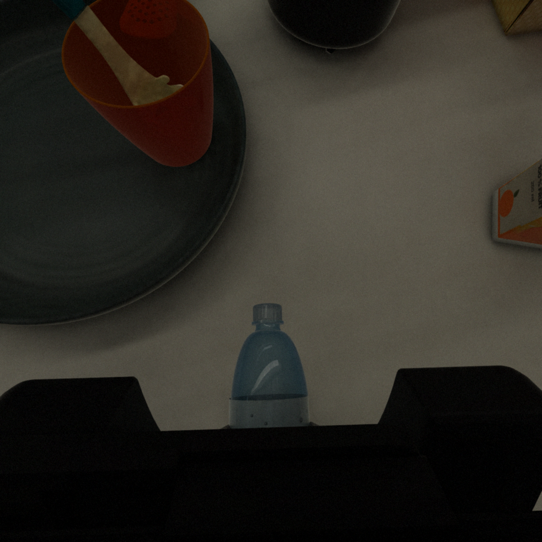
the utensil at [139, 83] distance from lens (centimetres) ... 21
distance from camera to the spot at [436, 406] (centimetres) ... 5
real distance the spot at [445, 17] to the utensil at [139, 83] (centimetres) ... 27
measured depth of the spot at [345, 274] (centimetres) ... 24
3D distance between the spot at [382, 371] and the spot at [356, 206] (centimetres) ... 12
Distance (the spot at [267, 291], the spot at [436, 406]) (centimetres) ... 19
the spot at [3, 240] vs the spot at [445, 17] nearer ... spot at [3, 240]
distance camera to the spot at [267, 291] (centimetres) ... 23
